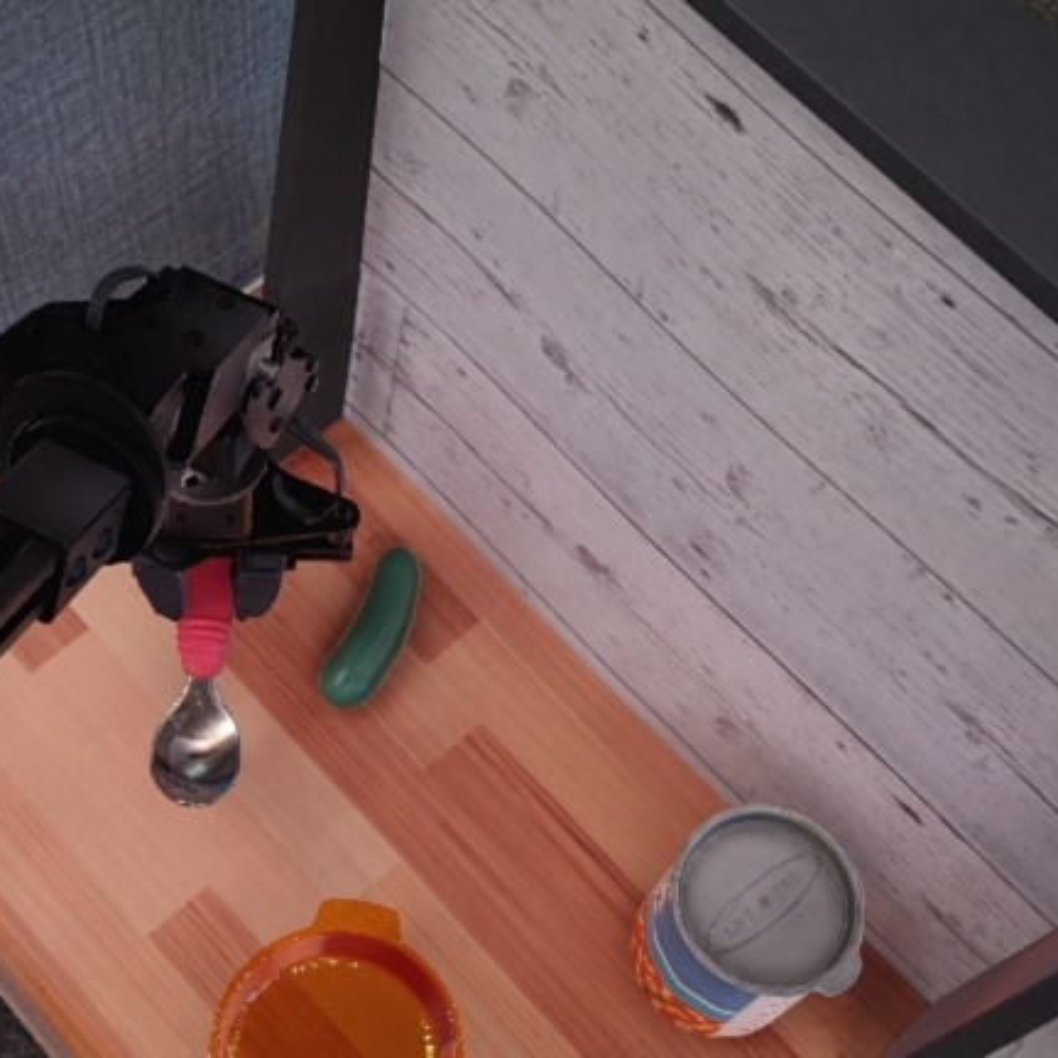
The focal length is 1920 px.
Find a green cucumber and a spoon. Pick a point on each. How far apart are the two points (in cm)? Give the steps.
Green cucumber: pixel (383, 615), depth ≈ 73.3 cm
Spoon: pixel (189, 733), depth ≈ 67.8 cm
Offset in the image plane ≈ 7.9 cm
Depth offset = 73.3 - 67.8 = 5.5 cm
Total distance = sqrt(offset in the image plane^2 + depth offset^2) = sqrt(7.9^2 + 5.5^2) = 9.6 cm
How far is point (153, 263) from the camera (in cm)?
79.4
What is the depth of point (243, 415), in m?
0.542
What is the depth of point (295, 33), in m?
0.556
